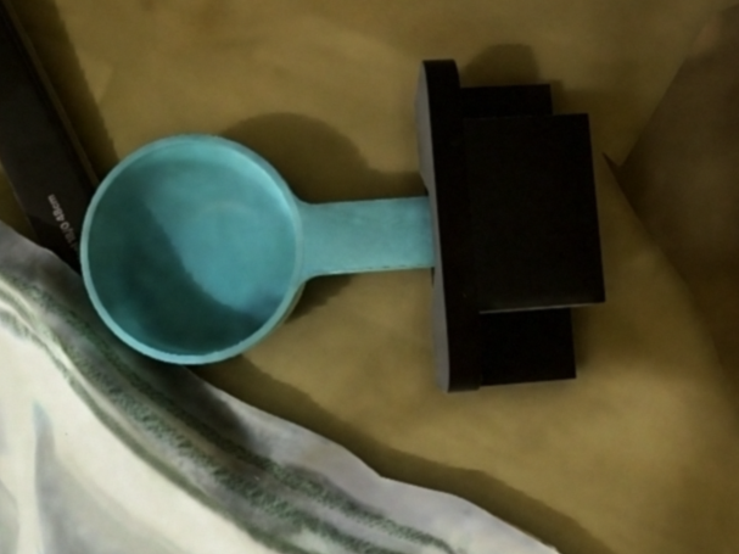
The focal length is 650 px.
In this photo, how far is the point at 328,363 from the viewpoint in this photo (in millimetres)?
233

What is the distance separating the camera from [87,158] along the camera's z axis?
246 millimetres

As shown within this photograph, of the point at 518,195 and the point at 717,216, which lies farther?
the point at 717,216

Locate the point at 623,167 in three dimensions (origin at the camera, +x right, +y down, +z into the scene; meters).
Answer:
(0.089, -0.038, 0.223)

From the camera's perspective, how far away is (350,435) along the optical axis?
22.9 centimetres

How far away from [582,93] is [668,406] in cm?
11.3

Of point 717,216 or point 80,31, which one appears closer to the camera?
point 717,216

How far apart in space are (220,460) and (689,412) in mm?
156

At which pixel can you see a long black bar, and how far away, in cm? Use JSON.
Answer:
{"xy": [4, 112], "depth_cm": 24.2}

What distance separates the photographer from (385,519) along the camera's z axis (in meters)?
0.205

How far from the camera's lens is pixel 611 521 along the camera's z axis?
0.213 metres

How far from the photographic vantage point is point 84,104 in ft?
0.839

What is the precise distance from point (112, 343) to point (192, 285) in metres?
0.035

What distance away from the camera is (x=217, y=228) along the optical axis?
239mm

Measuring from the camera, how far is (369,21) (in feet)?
0.800

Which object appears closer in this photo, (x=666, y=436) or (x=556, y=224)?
(x=556, y=224)

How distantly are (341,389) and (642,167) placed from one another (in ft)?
0.427

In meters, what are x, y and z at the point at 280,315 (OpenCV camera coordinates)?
(-0.027, 0.012, 0.202)

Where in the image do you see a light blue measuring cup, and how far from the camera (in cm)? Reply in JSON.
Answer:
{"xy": [199, 229], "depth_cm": 24.0}
